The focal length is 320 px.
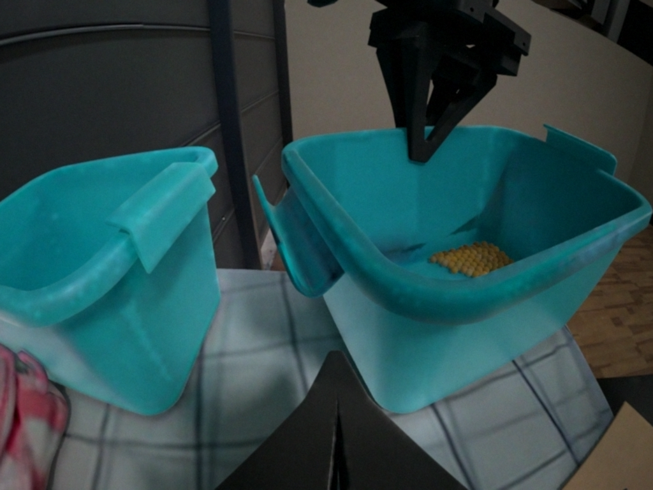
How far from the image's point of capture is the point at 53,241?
0.201 m

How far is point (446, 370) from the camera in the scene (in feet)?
0.366

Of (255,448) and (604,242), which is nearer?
(604,242)

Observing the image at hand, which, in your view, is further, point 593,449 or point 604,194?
point 604,194

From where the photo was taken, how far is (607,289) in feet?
3.906

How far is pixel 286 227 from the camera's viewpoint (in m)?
0.136

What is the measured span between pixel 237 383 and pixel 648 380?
114.0cm

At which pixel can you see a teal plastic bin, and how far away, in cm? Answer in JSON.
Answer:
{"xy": [115, 311], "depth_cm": 9.8}

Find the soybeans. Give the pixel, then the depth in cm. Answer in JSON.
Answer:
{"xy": [482, 251], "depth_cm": 24.3}

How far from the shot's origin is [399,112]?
0.191 meters

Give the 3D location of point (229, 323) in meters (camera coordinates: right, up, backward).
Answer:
(-0.064, -0.052, -0.198)

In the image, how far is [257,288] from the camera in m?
0.228

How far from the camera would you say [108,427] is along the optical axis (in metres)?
0.128

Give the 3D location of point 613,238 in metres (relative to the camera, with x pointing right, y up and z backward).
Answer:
(0.113, 0.003, -0.089)

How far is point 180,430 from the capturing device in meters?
0.134

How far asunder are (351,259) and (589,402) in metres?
0.179

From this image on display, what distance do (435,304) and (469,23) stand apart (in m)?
0.172

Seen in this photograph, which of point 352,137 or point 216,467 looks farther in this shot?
point 352,137

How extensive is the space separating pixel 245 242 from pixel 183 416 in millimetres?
1047
